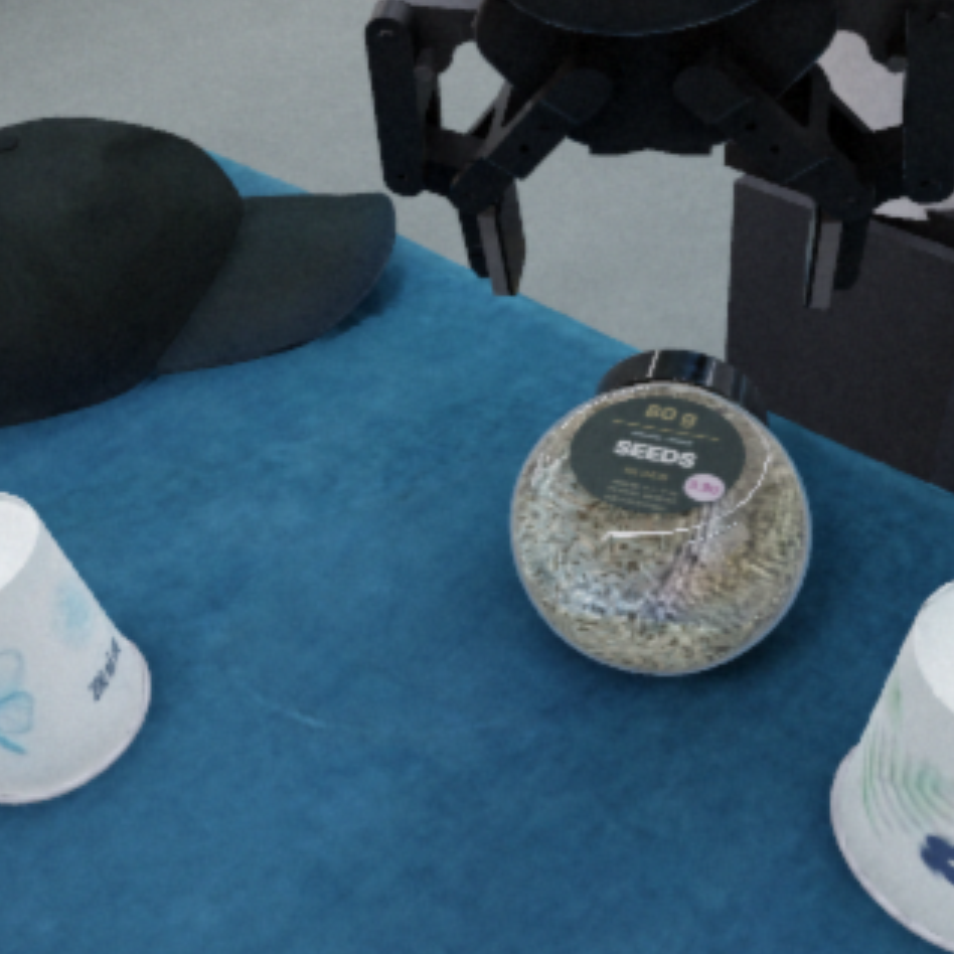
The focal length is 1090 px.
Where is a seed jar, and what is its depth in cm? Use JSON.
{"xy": [662, 566], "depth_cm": 31.8}
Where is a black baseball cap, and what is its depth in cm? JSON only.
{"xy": [28, 230], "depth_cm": 49.0}
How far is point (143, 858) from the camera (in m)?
0.34
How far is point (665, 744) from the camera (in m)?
0.34
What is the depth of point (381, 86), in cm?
28.0
